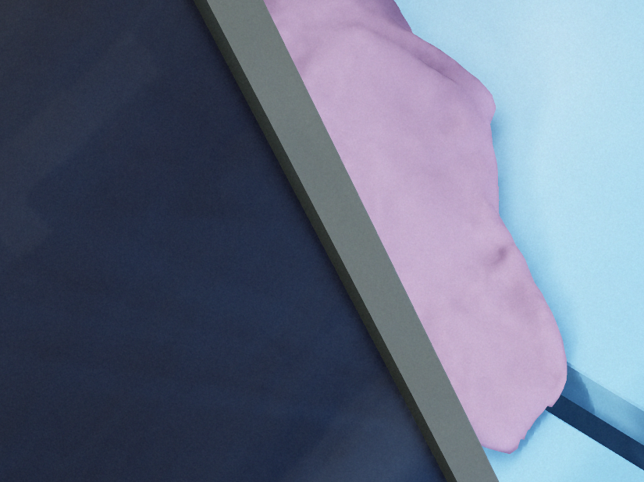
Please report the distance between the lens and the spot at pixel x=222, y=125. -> It's roughly 0.355 m from the lens.
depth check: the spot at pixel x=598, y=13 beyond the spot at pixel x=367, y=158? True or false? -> true
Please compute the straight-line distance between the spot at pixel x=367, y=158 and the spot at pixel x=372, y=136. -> I'd say 0.008 m.
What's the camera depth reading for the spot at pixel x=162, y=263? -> Depth: 0.350 m.
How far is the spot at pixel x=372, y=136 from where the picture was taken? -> Maybe 0.586 m.
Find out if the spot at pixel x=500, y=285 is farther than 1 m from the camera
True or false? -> false
